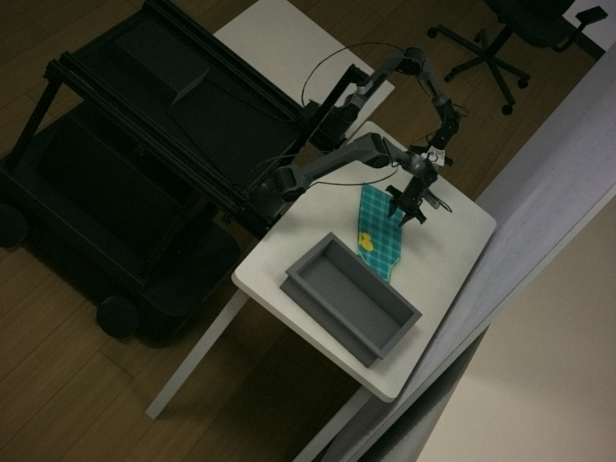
Judging by the image, how wide do you think the tub at [353, 315] is? Tell me briefly.

About 38 cm, judging by the image.

If I'm looking through this camera, how far away is the tub at [353, 315]? Tell me briefly.

About 399 cm.

